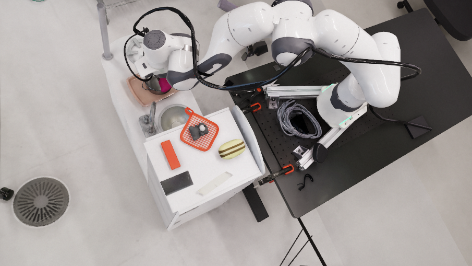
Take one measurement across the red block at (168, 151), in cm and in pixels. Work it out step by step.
Physical span ≈ 9.3 cm
Edge pixels: (164, 141), (176, 168)
Apparent span = √((176 − 164)² + (168 − 141)²) = 30 px
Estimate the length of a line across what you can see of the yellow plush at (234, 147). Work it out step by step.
Physical span ≈ 8.6 cm
Edge pixels: (219, 155), (244, 143)
Apparent span = √((244 − 219)² + (155 − 143)²) = 28 px
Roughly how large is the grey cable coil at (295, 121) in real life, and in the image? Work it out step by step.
Physical span ≈ 17.9 cm
Edge pixels: (280, 106), (312, 138)
Apparent span = √((312 − 280)² + (138 − 106)²) = 45 px
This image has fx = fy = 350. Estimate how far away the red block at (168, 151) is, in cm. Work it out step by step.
Distance from the camera = focal length × physical span / apparent span = 350 × 9.3 / 30 = 108.5 cm
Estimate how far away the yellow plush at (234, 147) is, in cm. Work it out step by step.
Distance from the camera = focal length × physical span / apparent span = 350 × 8.6 / 28 = 107.5 cm
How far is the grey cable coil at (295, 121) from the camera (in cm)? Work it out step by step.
Distance from the camera = focal length × physical span / apparent span = 350 × 17.9 / 45 = 139.2 cm
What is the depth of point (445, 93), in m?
1.723
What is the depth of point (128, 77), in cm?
153.3
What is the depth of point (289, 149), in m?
1.358
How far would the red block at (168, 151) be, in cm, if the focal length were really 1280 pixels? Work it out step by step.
Distance from the camera = focal length × physical span / apparent span = 1280 × 9.3 / 30 = 396.8 cm
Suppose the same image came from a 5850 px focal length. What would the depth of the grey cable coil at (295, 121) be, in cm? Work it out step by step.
Distance from the camera = focal length × physical span / apparent span = 5850 × 17.9 / 45 = 2327.0 cm
